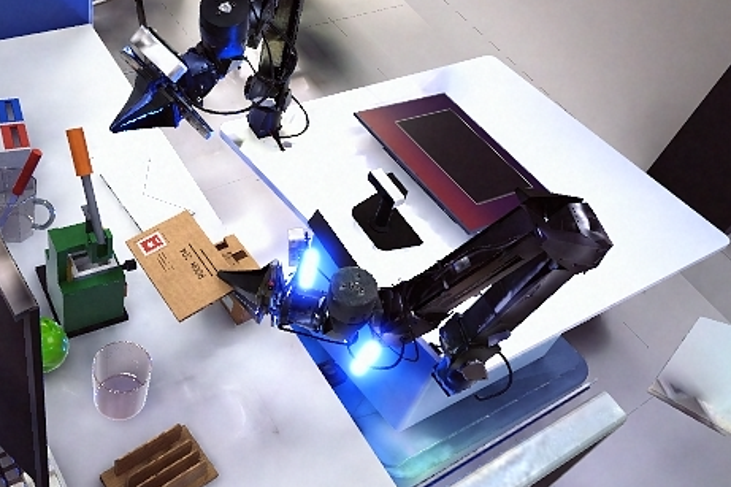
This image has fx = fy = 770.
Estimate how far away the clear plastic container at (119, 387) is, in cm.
105.3
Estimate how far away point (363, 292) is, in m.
0.95
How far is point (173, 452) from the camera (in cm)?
99.4
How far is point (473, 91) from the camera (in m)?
1.73
